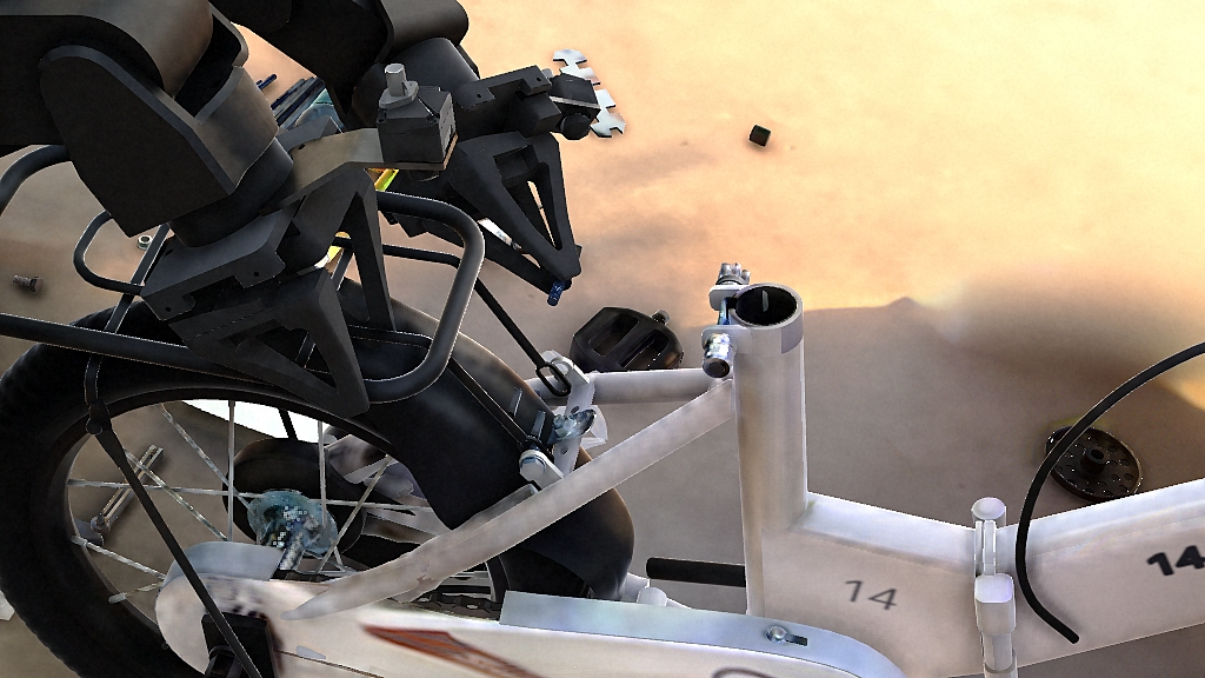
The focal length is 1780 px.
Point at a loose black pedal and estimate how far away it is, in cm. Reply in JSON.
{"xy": [643, 339], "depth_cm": 135.6}
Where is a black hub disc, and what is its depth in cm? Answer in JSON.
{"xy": [1100, 469], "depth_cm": 135.1}
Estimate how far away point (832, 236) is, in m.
1.521
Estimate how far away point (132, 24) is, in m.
0.667
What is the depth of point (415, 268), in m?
1.405
